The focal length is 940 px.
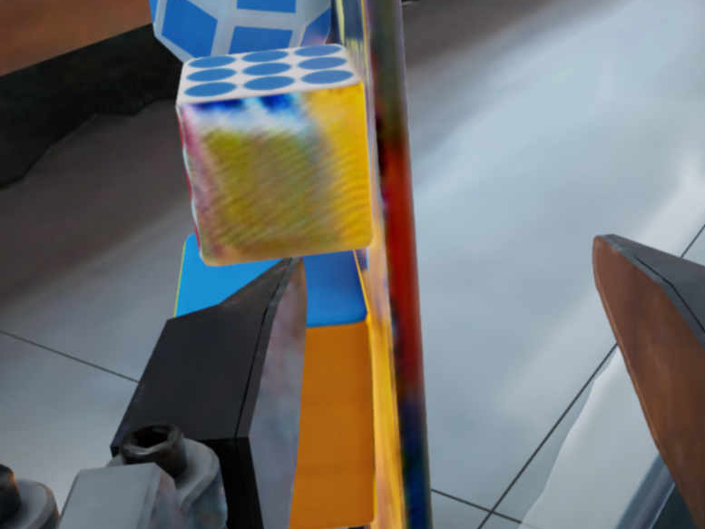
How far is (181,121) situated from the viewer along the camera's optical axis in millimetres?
159

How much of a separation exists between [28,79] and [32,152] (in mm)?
164

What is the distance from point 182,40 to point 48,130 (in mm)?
1198

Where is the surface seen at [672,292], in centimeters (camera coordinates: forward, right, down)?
(10.2, 3.5, 0.3)

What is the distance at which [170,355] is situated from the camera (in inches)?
3.88

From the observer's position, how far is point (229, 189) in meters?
0.164

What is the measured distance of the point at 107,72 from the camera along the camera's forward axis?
1426 mm

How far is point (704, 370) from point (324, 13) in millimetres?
148

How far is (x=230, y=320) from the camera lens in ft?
0.344

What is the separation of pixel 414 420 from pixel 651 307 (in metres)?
0.061

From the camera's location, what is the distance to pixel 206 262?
0.170m

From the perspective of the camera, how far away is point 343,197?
167mm

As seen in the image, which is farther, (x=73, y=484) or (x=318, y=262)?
(x=318, y=262)

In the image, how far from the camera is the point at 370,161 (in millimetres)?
173

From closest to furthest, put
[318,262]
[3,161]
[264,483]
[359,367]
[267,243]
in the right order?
1. [264,483]
2. [267,243]
3. [359,367]
4. [318,262]
5. [3,161]

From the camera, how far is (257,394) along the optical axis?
89 millimetres

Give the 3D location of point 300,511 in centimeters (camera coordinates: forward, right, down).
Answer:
(22.2, -1.2, 5.9)

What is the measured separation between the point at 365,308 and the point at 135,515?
148 millimetres

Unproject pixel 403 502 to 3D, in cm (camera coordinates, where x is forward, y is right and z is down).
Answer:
(16.7, 0.9, 4.2)

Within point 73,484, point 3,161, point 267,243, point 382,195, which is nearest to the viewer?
point 73,484

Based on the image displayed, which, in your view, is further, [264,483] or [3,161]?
[3,161]

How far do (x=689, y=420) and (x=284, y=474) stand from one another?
43 millimetres

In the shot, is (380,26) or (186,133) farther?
(186,133)
